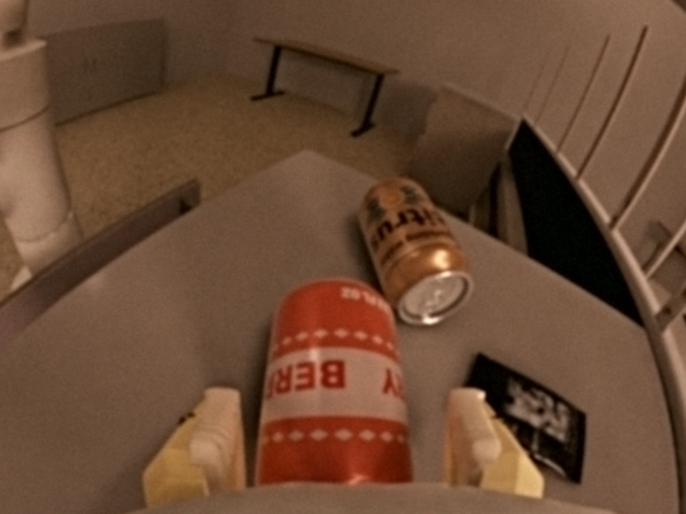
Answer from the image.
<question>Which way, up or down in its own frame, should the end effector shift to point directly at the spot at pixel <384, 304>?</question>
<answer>up</answer>
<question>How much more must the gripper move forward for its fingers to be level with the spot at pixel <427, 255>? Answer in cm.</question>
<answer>4.7 centimetres</answer>
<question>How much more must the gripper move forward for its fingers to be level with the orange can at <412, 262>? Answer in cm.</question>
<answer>4.9 centimetres</answer>
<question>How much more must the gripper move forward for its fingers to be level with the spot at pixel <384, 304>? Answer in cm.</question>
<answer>1.0 centimetres</answer>
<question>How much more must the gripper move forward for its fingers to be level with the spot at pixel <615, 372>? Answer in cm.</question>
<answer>9.3 centimetres</answer>
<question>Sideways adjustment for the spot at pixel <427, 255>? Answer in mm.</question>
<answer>52 millimetres right</answer>
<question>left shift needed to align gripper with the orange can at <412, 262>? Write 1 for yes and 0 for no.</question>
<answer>0</answer>
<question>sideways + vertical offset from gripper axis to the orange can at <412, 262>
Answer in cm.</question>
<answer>4.3 centimetres right / 7.1 centimetres up</answer>
